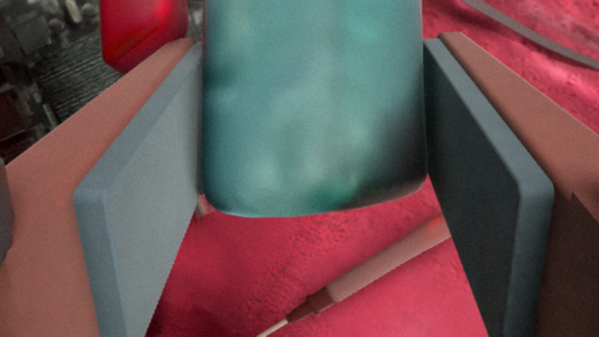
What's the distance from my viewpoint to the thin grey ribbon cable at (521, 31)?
24.4 centimeters

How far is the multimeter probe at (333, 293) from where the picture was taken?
25.4 centimeters

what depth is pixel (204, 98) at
9.5 centimeters

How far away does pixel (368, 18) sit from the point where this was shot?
8.8 centimeters

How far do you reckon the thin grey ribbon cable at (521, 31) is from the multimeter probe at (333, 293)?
13.0 centimeters

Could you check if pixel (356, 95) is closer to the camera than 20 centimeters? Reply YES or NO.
YES

